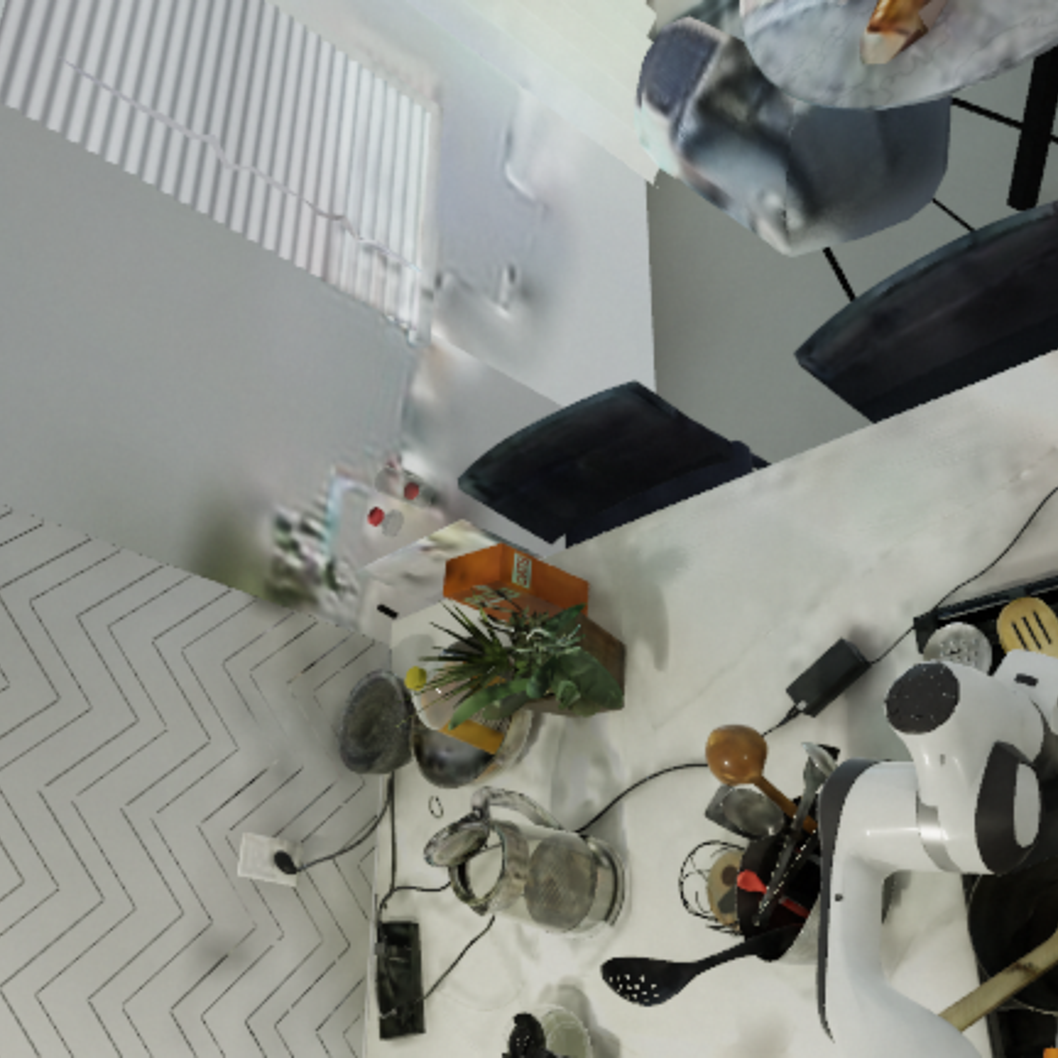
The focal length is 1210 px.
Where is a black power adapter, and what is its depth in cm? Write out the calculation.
Position in the image: (831, 686)
Edge pixels: (796, 706), (859, 649)
Span in the image = √((859 - 796)² + (706 - 649)²) = 85 px
Real span ≈ 11.5 cm
Depth = focal length × real span / span in the image = 1210 × 11.5 / 85 = 163.7 cm
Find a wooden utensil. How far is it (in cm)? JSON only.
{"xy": [1005, 618], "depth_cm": 138.0}
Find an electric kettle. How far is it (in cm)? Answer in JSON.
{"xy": [542, 853], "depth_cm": 176.0}
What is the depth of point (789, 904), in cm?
152.9
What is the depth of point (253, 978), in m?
2.080
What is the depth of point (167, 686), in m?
2.155
